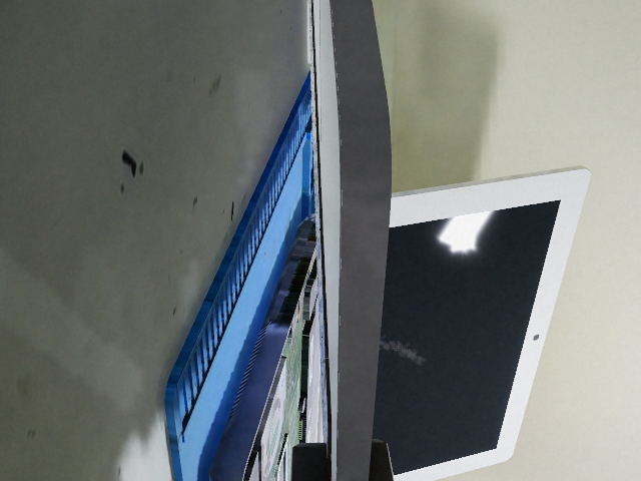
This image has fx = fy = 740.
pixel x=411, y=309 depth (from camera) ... 516 mm.
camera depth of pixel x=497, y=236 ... 504 mm.
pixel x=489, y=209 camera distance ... 488 mm.
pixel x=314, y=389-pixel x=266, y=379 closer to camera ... Pixel x=266, y=379.
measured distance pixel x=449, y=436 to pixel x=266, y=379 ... 335 mm.
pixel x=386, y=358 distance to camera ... 536 mm.
